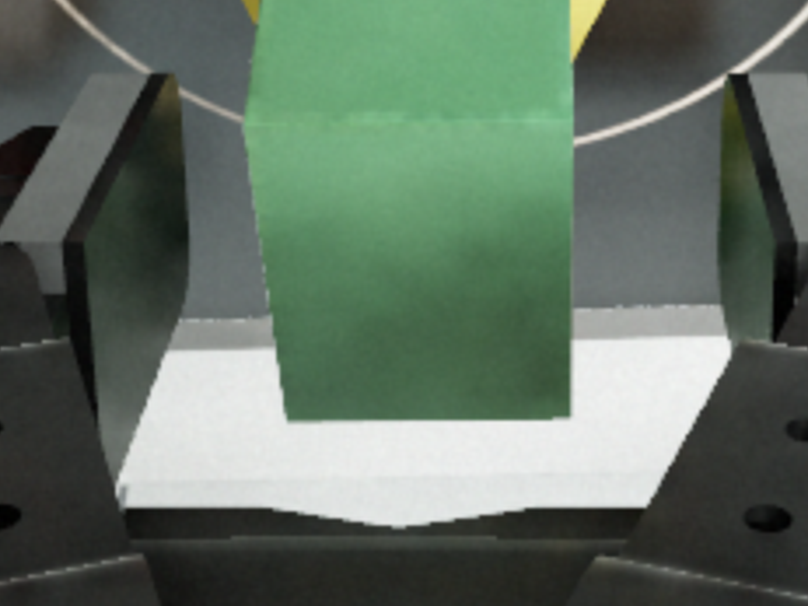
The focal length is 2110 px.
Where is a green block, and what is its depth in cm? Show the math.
Position in the image: (376, 96)
Opposite edges: (245, 134), (573, 134)
Span in the image = 573 - 245 = 328 px
True span ≈ 2.6 cm
Distance = focal length * true span / span in the image = 2110 * 2.6 / 328 = 16.7 cm
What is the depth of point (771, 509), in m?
0.106
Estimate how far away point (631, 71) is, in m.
0.268
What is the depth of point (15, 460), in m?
0.110
